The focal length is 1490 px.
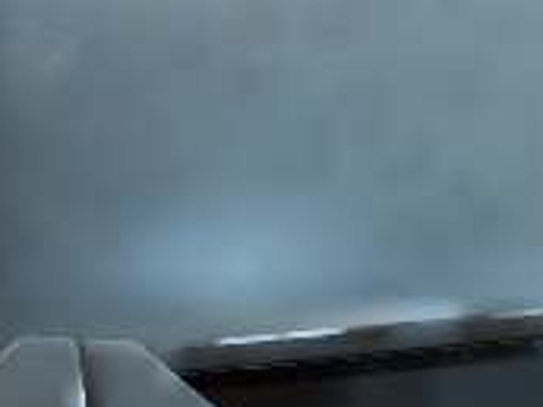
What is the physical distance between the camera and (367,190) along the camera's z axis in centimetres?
21.7

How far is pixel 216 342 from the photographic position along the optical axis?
0.572 feet

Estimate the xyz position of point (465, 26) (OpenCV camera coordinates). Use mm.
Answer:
(37, -34, 299)

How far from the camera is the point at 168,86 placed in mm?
261

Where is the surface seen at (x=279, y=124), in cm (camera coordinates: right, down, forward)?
(0.1, -1.3, 24.3)

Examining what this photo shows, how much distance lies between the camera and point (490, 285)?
189mm

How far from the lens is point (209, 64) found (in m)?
0.27

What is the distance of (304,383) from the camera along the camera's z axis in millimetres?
366

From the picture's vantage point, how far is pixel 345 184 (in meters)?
0.22

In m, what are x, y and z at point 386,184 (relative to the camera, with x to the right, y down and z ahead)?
(0.016, -0.003, 0.219)

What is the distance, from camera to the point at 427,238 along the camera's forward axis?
20.1cm

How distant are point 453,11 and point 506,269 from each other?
126 millimetres

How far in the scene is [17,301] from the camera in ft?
0.59
